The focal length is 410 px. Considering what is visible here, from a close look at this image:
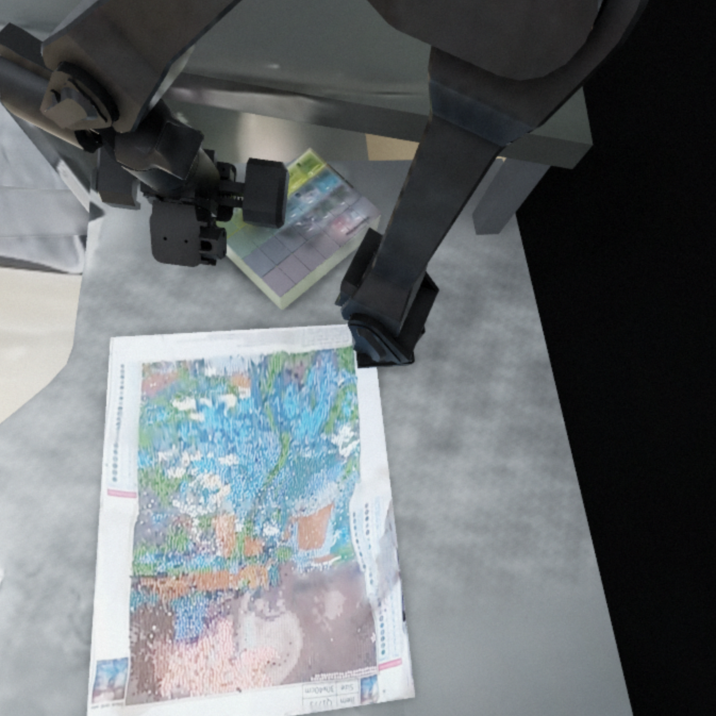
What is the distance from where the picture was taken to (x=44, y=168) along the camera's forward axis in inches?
25.38

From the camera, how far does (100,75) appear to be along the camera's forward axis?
0.228m

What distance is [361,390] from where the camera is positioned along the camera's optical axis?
0.477m

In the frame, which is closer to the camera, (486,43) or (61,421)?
(486,43)

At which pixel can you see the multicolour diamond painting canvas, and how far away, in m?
(221, 559), 0.409 m

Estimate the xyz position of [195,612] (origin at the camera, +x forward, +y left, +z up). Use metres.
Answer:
(0.393, 0.159, -0.248)

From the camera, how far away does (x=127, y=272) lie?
49.5 cm

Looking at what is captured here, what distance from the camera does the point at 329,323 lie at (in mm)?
503

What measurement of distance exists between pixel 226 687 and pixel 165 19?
0.504 metres

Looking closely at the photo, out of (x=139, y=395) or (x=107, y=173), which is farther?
(x=139, y=395)

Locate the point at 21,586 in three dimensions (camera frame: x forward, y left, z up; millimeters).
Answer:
(390, 330, -225)

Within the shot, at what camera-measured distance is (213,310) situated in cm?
49.1

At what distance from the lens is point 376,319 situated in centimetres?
35.7

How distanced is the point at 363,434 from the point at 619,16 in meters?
0.395

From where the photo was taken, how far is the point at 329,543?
0.426 meters

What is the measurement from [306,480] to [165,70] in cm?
36.4

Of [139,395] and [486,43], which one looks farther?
[139,395]

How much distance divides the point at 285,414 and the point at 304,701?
0.899 feet
